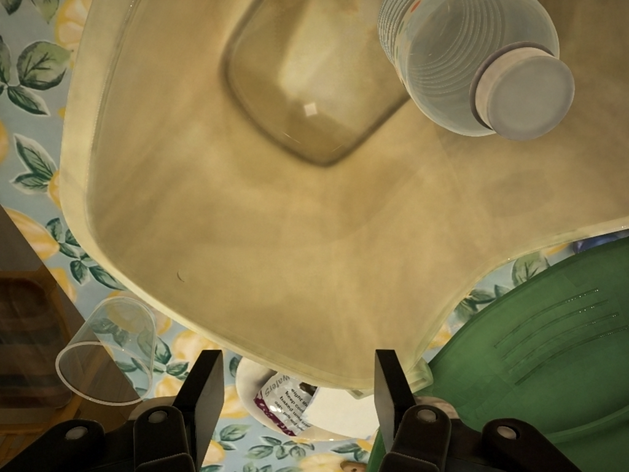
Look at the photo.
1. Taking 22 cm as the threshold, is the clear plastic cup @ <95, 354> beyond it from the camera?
Yes
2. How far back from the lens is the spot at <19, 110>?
38 cm
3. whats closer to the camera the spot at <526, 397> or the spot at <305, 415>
The spot at <526, 397>
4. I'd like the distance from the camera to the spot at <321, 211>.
33 cm
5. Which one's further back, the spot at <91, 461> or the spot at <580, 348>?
The spot at <580, 348>
